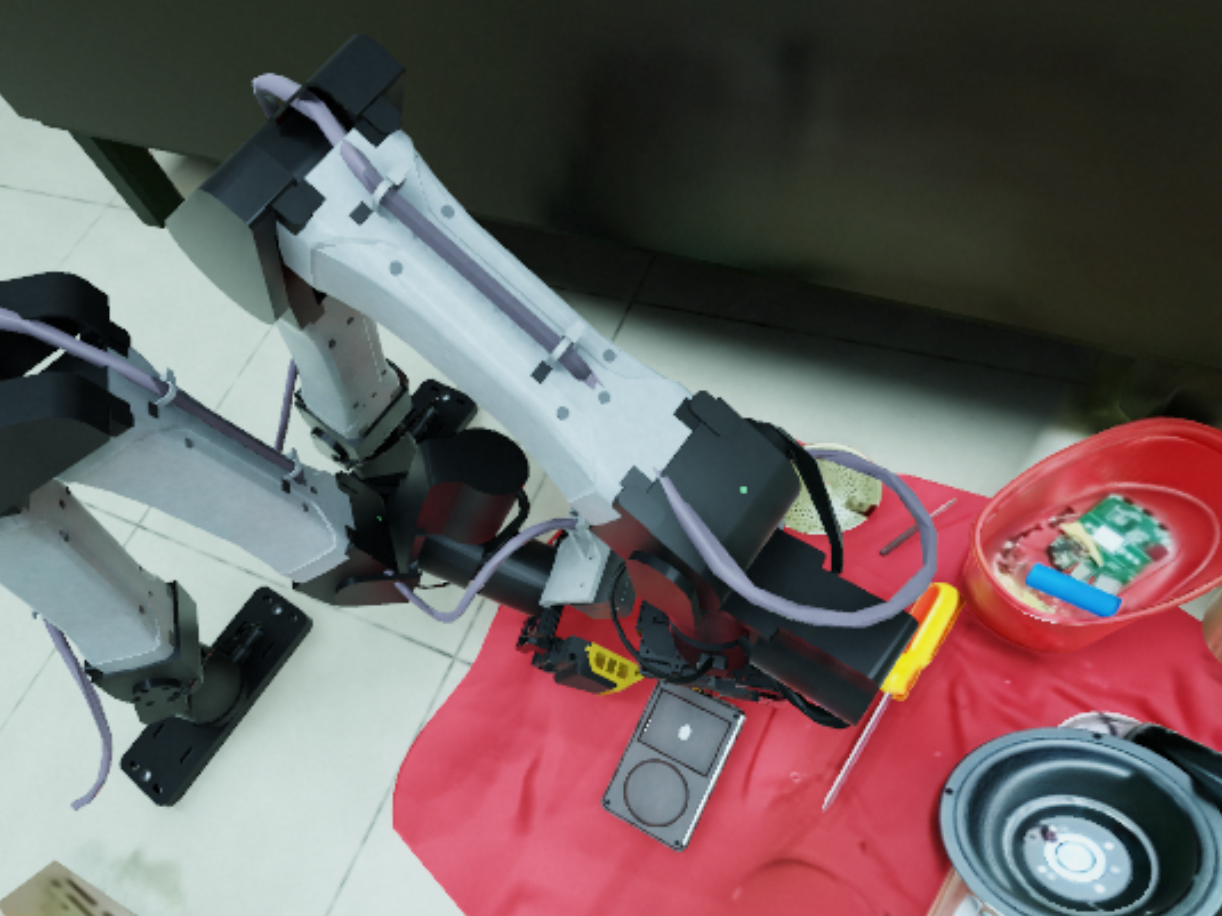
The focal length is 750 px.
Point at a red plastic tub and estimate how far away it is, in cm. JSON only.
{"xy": [1218, 519], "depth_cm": 53.6}
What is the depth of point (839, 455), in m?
0.432
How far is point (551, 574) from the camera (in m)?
0.545
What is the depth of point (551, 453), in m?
0.321
